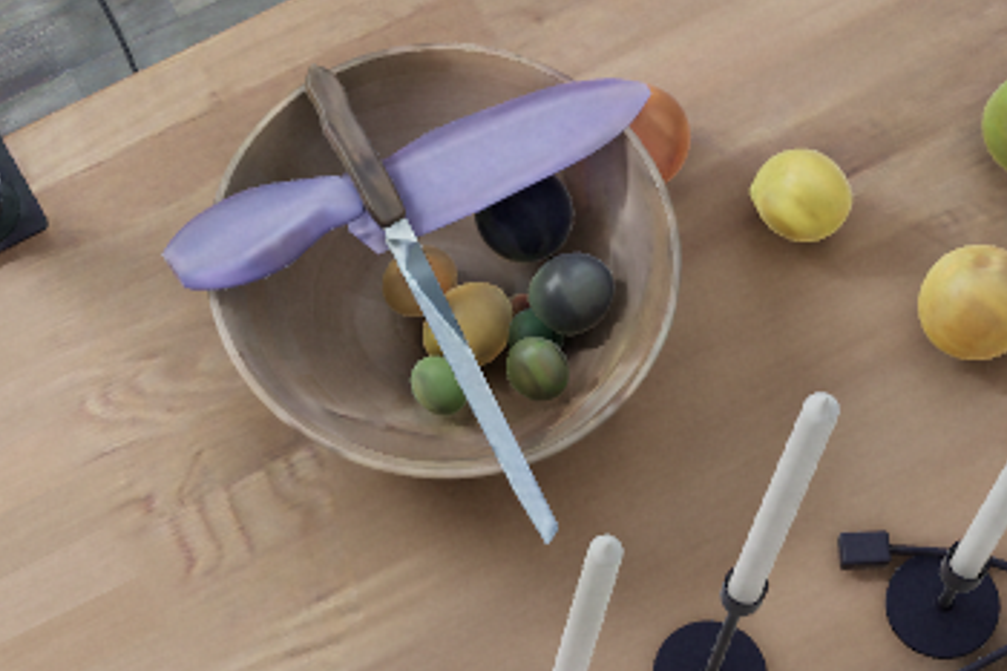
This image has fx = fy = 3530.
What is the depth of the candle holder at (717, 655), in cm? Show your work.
Physical span ≈ 6.8 cm
Opposite edges: (659, 649), (758, 649)
Span in the image = 758 - 659 = 99 px
Depth = focal length × physical span / span in the image = 3530 × 6.8 / 99 = 242.5 cm
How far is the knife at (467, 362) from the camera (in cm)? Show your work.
Physical span ≈ 36.9 cm
Opposite edges: (310, 66), (557, 532)
Span in the image = √((557 - 310)² + (532 - 66)²) = 527 px
Depth = focal length × physical span / span in the image = 3530 × 36.9 / 527 = 247.2 cm
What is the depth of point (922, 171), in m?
2.525
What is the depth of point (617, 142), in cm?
243.6
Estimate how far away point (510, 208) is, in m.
2.440
